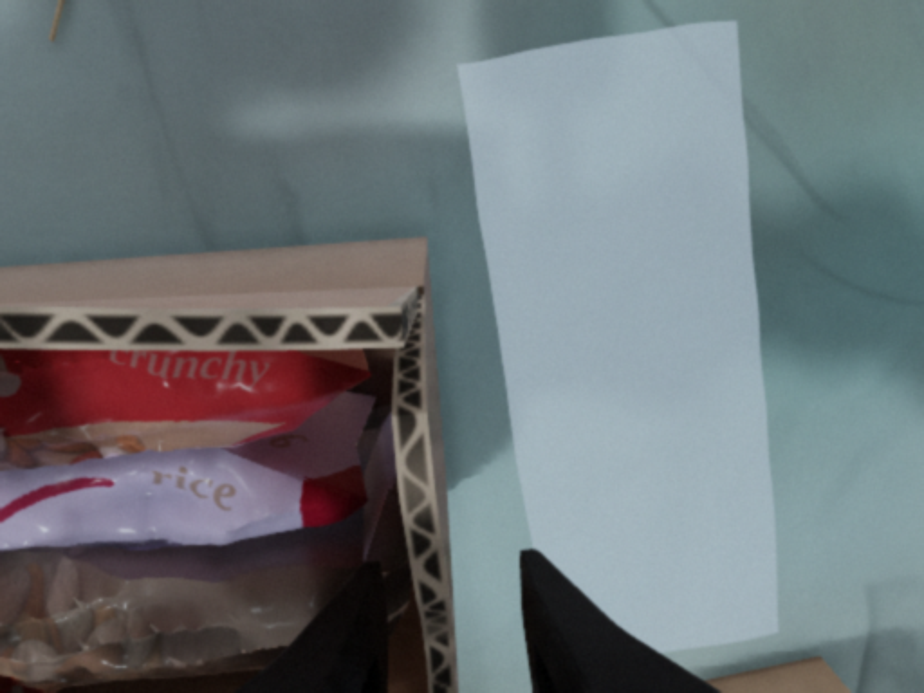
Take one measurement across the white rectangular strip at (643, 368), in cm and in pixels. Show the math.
Physical size ≈ 25.8 cm
Endpoints: (596, 37), (683, 649)
Apparent size = √((683 - 596)² + (649 - 37)²) = 618 px
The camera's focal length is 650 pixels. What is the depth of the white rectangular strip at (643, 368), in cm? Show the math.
Depth = focal length × physical size / apparent size = 650 × 25.8 / 618 = 27.1 cm
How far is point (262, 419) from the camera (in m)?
0.159
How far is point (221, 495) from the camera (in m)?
0.165
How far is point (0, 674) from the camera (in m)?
0.152
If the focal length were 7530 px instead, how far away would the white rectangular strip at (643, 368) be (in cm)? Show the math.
Depth = focal length × physical size / apparent size = 7530 × 25.8 / 618 = 314.4 cm
